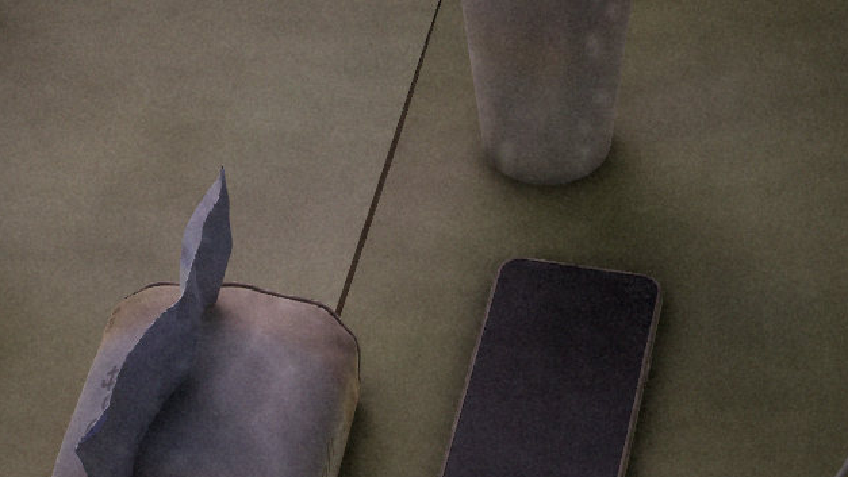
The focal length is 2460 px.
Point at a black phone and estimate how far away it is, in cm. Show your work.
Pixel: (567, 327)
Edges: (463, 388), (635, 427)
Size in the image = sqrt((635 - 463)**2 + (427 - 388)**2) = 176 px
Actual size ~ 7.2 cm
Depth = focal length * actual size / size in the image = 2460 * 7.2 / 176 = 100.6 cm
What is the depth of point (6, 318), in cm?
105.9
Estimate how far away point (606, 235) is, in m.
1.077
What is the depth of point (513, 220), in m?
1.086
